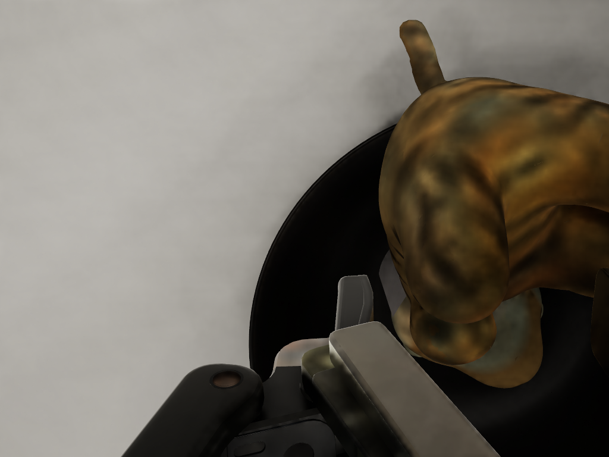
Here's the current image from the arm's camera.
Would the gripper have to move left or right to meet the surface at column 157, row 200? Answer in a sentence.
That's left.
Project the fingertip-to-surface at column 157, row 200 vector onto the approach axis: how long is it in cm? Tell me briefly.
Around 13.2 cm to go.
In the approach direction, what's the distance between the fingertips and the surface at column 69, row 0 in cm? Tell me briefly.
The surface at column 69, row 0: 14.7 cm.
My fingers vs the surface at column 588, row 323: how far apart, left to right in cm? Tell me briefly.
Something like 7.3 cm to the right.
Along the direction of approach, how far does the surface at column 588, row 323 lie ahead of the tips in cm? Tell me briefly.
Around 11.6 cm to go.
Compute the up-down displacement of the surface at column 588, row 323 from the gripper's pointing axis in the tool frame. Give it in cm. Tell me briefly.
6.6 cm down.
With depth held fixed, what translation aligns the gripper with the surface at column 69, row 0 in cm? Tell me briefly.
Just 14.8 cm to the left and 6.3 cm up.
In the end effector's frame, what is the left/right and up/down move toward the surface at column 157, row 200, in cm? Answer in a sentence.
To center the surface at column 157, row 200 on the tool axis, the gripper moves 11.3 cm to the left and 1.9 cm down.
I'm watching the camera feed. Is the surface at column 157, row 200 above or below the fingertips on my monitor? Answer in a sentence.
In the image, the surface at column 157, row 200 is above the fingertips.
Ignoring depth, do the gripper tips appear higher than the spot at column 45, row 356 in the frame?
Yes.
